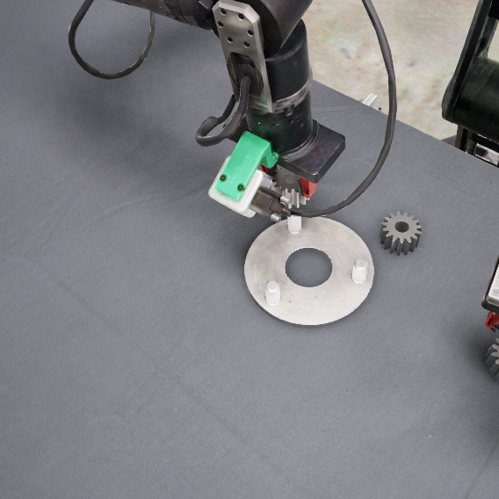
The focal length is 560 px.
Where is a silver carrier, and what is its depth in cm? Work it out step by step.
Location: (342, 289)
Edges: (244, 268), (373, 276)
Span in pixels = sqrt((373 - 244)^2 + (276 - 268)^2) = 129 px
Actual span ≈ 13.6 cm
Depth = focal length * actual span / span in pixels = 560 * 13.6 / 129 = 59.0 cm
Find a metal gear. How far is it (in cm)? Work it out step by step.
Location: (393, 229)
Edges: (396, 251), (405, 211)
Span in pixels = sqrt((405 - 396)^2 + (251 - 211)^2) = 41 px
Actual span ≈ 4.4 cm
Depth = focal length * actual span / span in pixels = 560 * 4.4 / 41 = 60.1 cm
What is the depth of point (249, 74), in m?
0.411
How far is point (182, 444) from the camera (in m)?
0.497
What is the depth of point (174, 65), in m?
0.817
